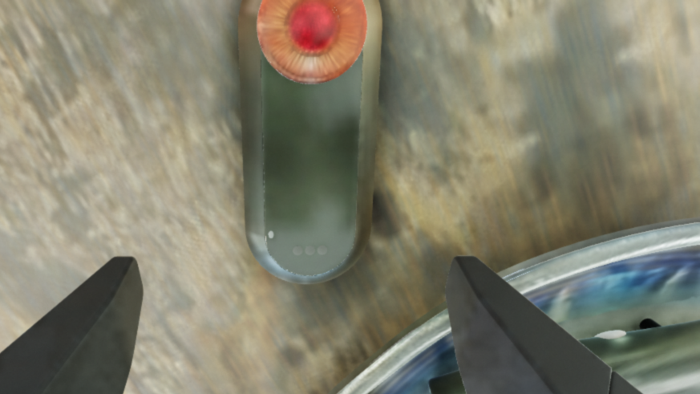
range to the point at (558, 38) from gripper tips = 12.2cm
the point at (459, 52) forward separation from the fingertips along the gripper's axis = 8.4cm
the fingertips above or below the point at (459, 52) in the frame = Below
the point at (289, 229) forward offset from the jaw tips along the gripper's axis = 4.4cm
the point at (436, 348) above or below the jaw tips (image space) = Below
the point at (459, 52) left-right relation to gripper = Right
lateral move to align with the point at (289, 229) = 0.1cm to the left
